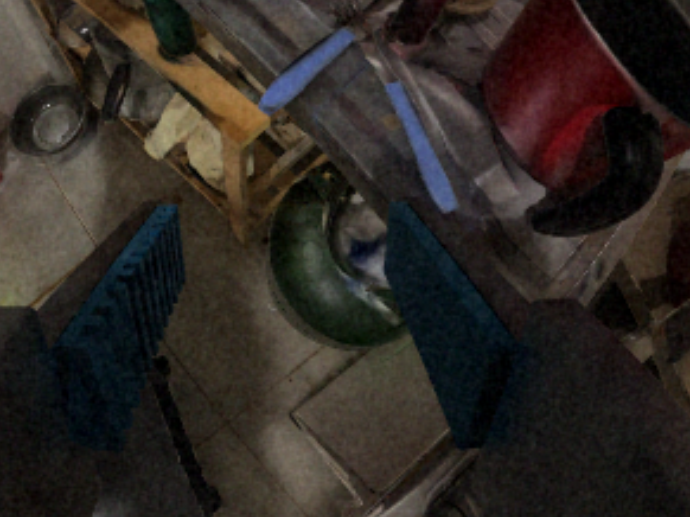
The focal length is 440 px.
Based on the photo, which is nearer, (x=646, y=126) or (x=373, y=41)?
(x=646, y=126)

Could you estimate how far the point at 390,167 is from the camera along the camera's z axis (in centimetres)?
28.2

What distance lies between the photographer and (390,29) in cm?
30.5

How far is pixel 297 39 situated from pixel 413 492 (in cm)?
36.2

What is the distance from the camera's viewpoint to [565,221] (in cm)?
24.8

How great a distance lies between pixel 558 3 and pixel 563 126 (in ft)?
0.251

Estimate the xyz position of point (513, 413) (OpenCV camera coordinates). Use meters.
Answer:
(0.018, 0.016, 0.043)

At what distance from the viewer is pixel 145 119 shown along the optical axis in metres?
0.836

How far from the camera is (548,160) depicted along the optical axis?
279 mm

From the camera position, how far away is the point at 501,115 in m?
0.293

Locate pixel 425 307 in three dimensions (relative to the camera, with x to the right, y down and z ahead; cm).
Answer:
(1.2, 0.7, 6.4)

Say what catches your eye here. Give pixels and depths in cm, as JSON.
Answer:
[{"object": "blue handled knife", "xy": [283, 86], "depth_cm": 27.2}, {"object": "blue handled utensil", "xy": [423, 148], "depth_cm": 28.8}, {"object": "red tall mug", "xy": [610, 112], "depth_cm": 20.0}]

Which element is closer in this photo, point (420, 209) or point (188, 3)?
point (420, 209)

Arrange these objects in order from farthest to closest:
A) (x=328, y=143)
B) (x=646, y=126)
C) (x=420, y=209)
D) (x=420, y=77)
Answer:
(x=420, y=77)
(x=328, y=143)
(x=646, y=126)
(x=420, y=209)

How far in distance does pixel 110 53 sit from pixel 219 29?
62.4cm

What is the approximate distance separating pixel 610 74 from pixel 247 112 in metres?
0.506

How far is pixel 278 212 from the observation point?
84.8 cm

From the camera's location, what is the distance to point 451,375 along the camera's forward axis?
53mm
